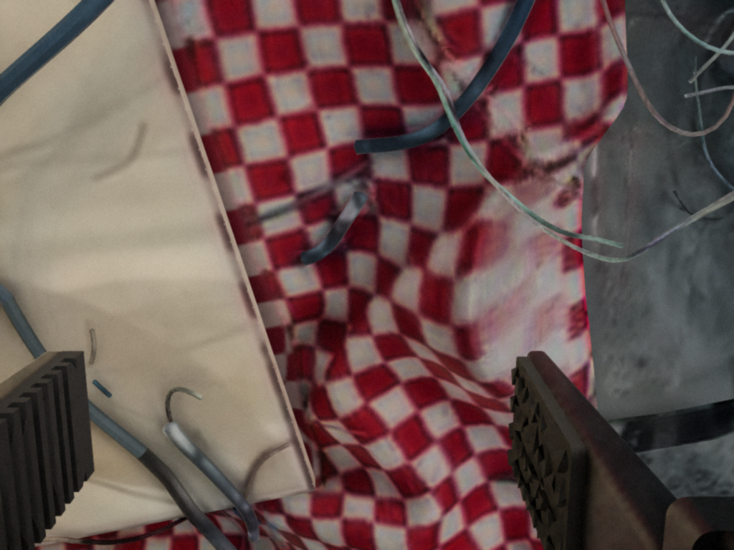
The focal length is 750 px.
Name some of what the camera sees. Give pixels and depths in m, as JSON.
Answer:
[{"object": "blue-grey cable", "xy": [39, 54], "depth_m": 0.168}]

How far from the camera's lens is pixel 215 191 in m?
0.24

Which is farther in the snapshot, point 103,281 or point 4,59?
point 103,281

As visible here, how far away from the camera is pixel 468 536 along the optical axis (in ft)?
0.98

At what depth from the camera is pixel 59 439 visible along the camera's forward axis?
0.419 feet

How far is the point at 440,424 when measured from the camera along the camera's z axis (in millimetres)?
289

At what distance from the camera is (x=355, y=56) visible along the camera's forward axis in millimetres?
236

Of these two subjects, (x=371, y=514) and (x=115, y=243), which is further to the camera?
(x=371, y=514)

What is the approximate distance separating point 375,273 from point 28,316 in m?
0.12

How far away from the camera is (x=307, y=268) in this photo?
276mm

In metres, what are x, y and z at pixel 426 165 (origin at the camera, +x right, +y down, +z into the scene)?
(0.020, -0.037, 0.252)

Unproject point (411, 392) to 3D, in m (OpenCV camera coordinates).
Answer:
(0.017, 0.045, 0.286)

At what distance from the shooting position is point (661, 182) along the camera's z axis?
391mm

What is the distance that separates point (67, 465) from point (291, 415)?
0.529 feet

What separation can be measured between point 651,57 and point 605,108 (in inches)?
6.41

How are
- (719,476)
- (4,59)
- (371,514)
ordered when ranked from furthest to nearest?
(719,476), (371,514), (4,59)

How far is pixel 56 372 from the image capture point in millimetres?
126

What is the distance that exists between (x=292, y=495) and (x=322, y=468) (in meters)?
0.02
